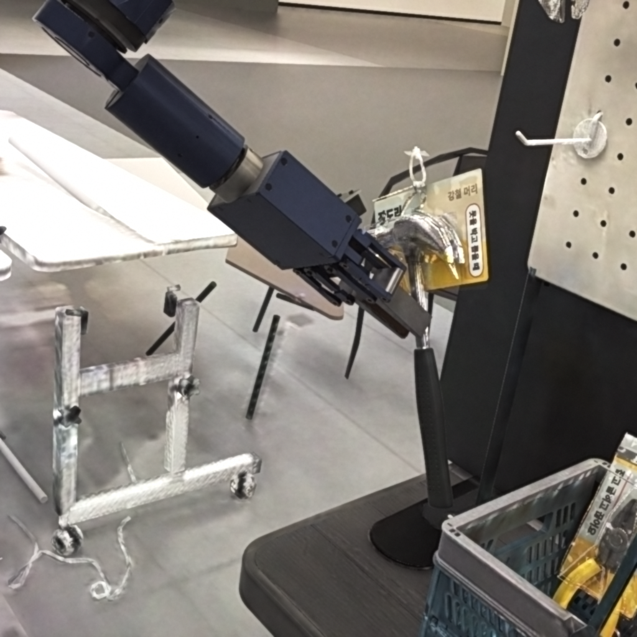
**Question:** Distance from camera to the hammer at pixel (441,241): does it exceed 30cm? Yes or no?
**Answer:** yes

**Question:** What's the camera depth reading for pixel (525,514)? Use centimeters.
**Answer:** 69.8

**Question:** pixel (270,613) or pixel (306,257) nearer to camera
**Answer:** pixel (306,257)

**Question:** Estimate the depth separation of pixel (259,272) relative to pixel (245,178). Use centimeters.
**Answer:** 201.1

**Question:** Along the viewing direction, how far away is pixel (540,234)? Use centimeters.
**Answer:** 81.2

